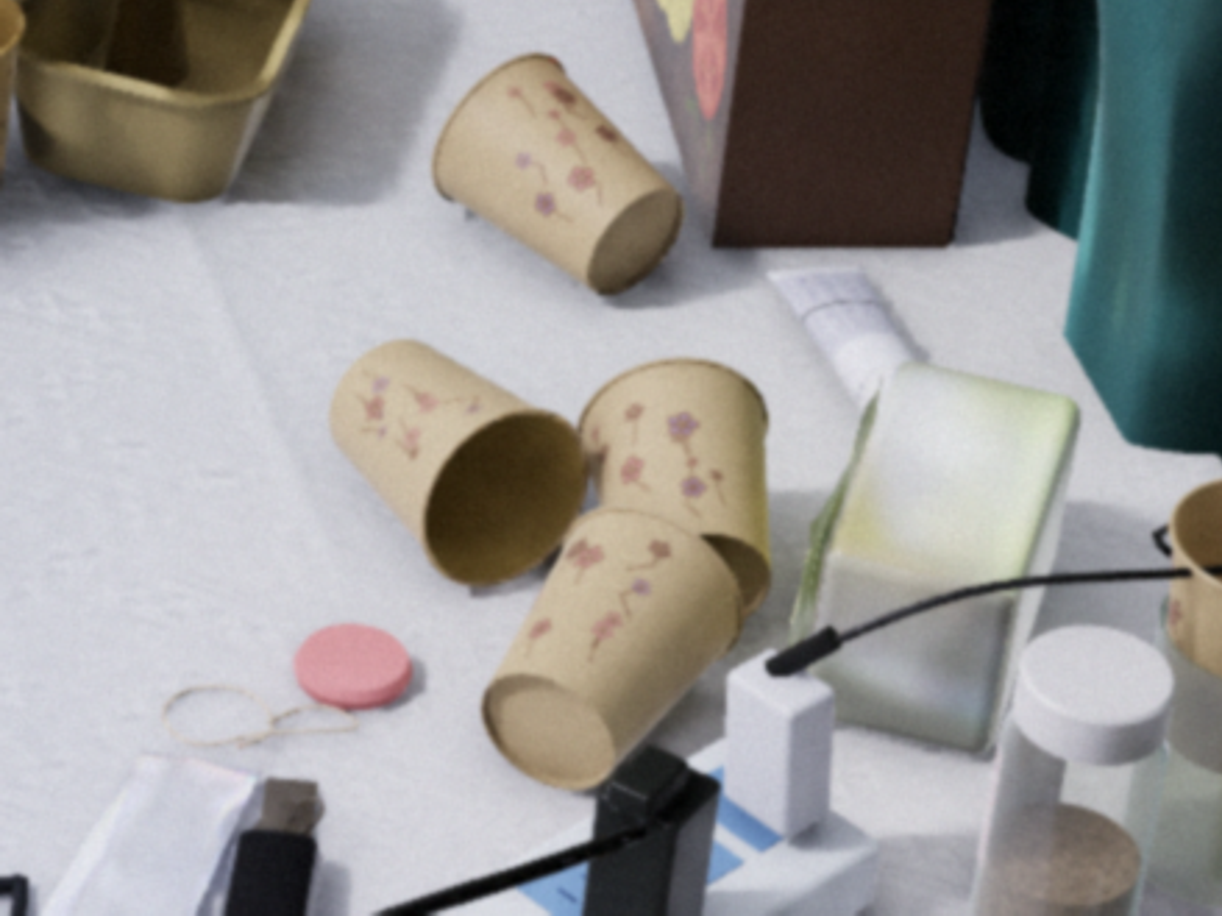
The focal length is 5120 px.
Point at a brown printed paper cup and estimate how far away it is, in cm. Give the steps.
Position in the image: (597, 627)
Edge pixels: (495, 747), (701, 537)
Apparent size = sqrt((701 - 495)^2 + (747 - 537)^2) = 294 px
Actual size ≈ 10.1 cm
Depth = focal length * actual size / apparent size = 5120 * 10.1 / 294 = 175.9 cm
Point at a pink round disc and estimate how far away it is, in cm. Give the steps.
Position in the image: (382, 675)
Edge pixels: (292, 666), (411, 666)
Apparent size = 411 - 292 = 119 px
Actual size ≈ 4.1 cm
Depth = focal length * actual size / apparent size = 5120 * 4.1 / 119 = 176.4 cm
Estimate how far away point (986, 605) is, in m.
1.765
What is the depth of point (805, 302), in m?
2.013
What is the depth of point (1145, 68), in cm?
191.1
